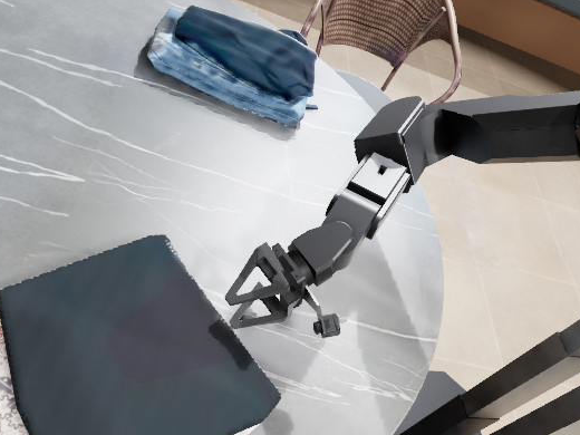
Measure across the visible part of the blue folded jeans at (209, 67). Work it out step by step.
Actual size: about 34.0 cm
Edges: (155, 30), (298, 129)
Size in the image = sqrt((298 - 155)^2 + (129 - 30)^2) = 174 px
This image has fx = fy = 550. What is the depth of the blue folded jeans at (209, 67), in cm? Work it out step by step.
Depth = focal length * actual size / size in the image = 550 * 34.0 / 174 = 107.5 cm
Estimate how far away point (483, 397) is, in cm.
104.8
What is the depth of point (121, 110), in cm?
99.6
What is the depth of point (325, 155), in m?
1.125
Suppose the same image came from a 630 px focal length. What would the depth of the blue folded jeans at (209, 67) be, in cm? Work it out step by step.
Depth = focal length * actual size / size in the image = 630 * 34.0 / 174 = 123.1 cm
